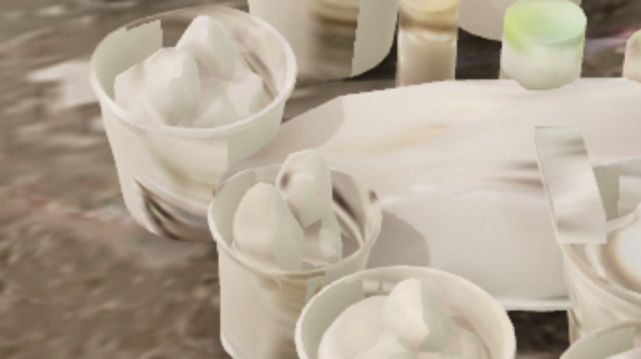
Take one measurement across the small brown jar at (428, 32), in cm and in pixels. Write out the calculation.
Real size ≈ 1.7 cm
Endpoints: (399, 31), (456, 34)
Size in the image = sqrt((456 - 399)^2 + (34 - 31)^2) = 57 px
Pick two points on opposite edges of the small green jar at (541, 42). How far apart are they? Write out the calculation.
Real size ≈ 2.4 cm
Endpoints: (502, 39), (582, 47)
Size in the image = sqrt((582 - 502)^2 + (47 - 39)^2) = 80 px
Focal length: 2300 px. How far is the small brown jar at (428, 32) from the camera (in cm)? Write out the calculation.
Depth = focal length * real size / size in the image = 2300 * 1.7 / 57 = 68.6 cm
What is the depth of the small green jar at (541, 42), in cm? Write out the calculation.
Depth = focal length * real size / size in the image = 2300 * 2.4 / 80 = 69.0 cm
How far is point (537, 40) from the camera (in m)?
0.672
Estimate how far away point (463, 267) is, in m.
0.622
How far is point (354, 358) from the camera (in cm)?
57.5
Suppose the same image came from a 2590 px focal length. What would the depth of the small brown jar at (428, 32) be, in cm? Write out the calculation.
Depth = focal length * real size / size in the image = 2590 * 1.7 / 57 = 77.2 cm
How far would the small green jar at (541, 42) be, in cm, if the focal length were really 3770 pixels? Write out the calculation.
Depth = focal length * real size / size in the image = 3770 * 2.4 / 80 = 113.1 cm
